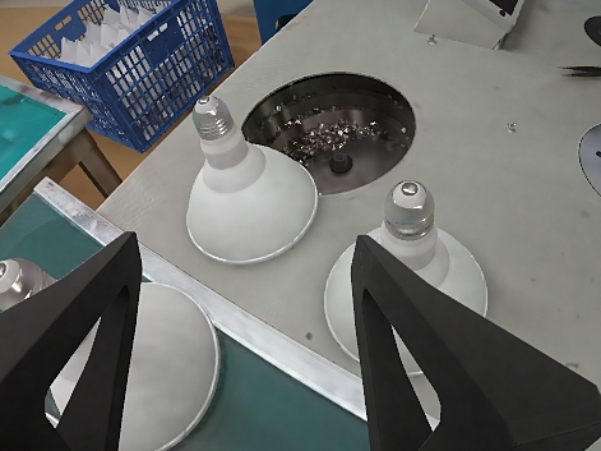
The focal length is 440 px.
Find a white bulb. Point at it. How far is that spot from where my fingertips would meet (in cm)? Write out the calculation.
Where the fingertips would meet: at (246, 251), depth ≈ 12.0 cm
White bulb: at (231, 196), depth ≈ 33.9 cm
Ahead = object depth - fingertip depth = 33.9 - 12.0 = 21.9 cm
Right of the fingertips ≈ -1.9 cm
Down from the fingertips ≈ -1.8 cm
Distance = √(ahead² + right² + down²) = √(21.9² + (-1.9)² + (-1.8)²) = 22.1 cm
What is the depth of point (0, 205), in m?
0.458
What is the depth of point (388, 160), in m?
0.487
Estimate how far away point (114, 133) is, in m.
1.762
